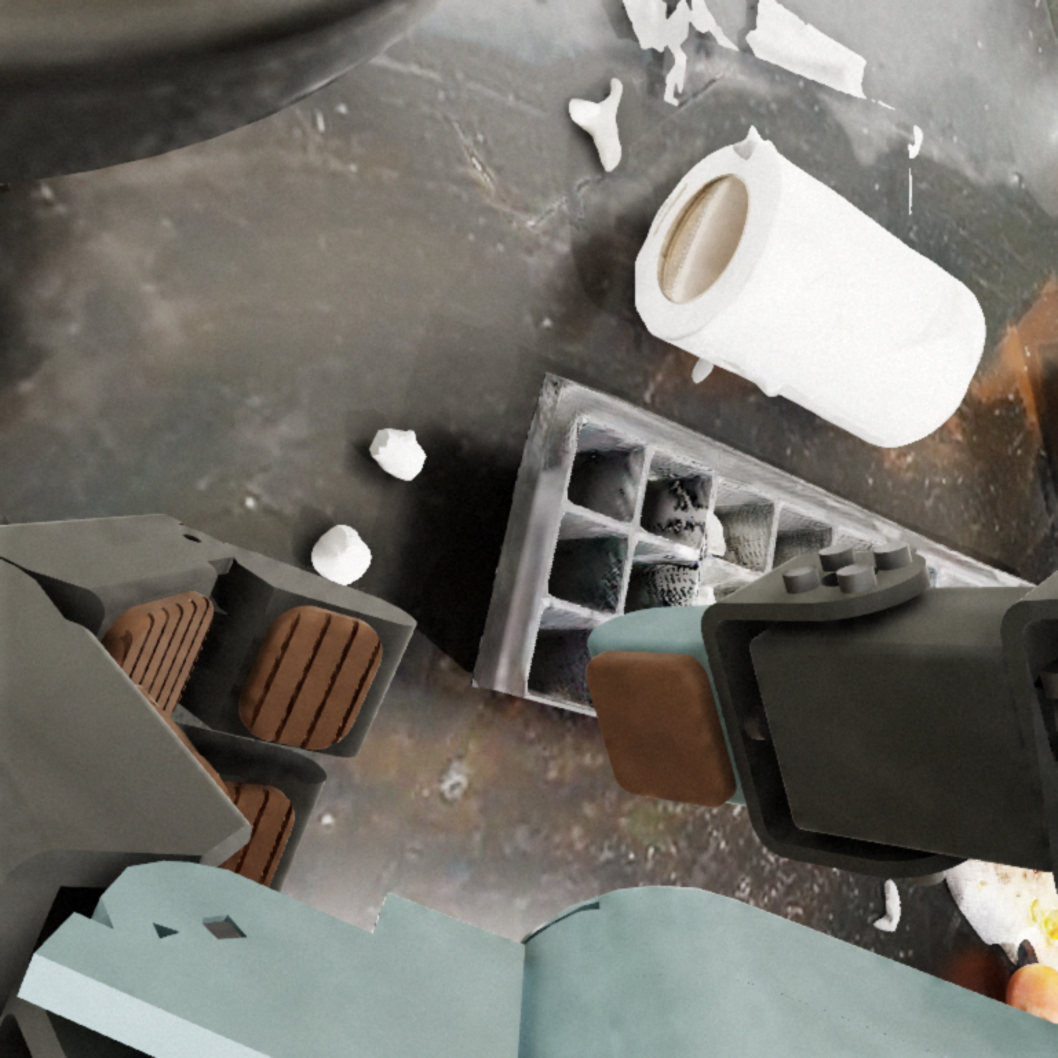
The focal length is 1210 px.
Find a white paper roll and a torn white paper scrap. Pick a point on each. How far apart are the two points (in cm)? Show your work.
White paper roll: at (868, 343), depth ~ 38.0 cm
Torn white paper scrap: at (809, 54), depth ~ 45.5 cm
Difference in the image plane ~ 12.0 cm
Depth difference = 45.5 - 38.0 = 7.5 cm
Distance = sqrt(difference in the image plane**2 + depth difference**2) = sqrt(12.0**2 + 7.5**2) = 14.2 cm
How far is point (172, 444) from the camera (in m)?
0.307
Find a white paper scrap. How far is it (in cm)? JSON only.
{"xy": [610, 156], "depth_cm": 39.5}
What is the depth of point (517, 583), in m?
0.316
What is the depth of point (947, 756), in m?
0.118
